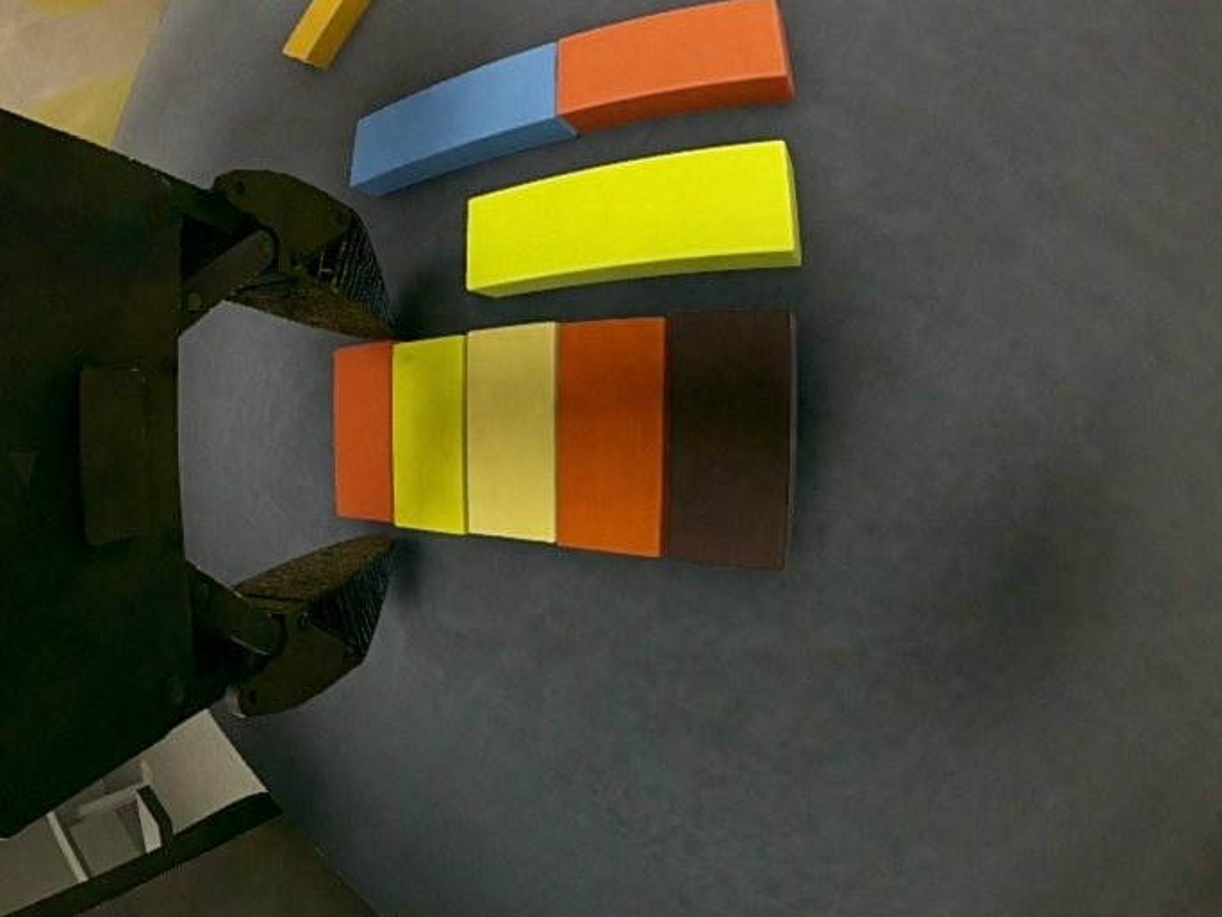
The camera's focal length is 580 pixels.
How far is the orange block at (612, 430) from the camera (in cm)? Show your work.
Actual size: about 5.7 cm
Endpoints: (612, 319), (612, 551)
Size in the image = 551 - 319 = 232 px
Depth = focal length * actual size / size in the image = 580 * 5.7 / 232 = 14.2 cm
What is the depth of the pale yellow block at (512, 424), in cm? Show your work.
Actual size: about 5.7 cm
Endpoints: (511, 536), (513, 326)
Size in the image = sqrt((513 - 511)^2 + (536 - 326)^2) = 210 px
Depth = focal length * actual size / size in the image = 580 * 5.7 / 210 = 15.7 cm
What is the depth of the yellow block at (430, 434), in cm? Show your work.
Actual size: about 5.7 cm
Endpoints: (429, 339), (431, 529)
Size in the image = sqrt((431 - 429)^2 + (529 - 339)^2) = 190 px
Depth = focal length * actual size / size in the image = 580 * 5.7 / 190 = 17.4 cm
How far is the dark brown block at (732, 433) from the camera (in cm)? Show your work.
Actual size: about 5.8 cm
Endpoints: (731, 567), (733, 310)
Size in the image = sqrt((733 - 731)^2 + (567 - 310)^2) = 257 px
Depth = focal length * actual size / size in the image = 580 * 5.8 / 257 = 13.1 cm
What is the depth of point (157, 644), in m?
0.065
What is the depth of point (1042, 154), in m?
0.090
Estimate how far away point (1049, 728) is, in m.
0.106
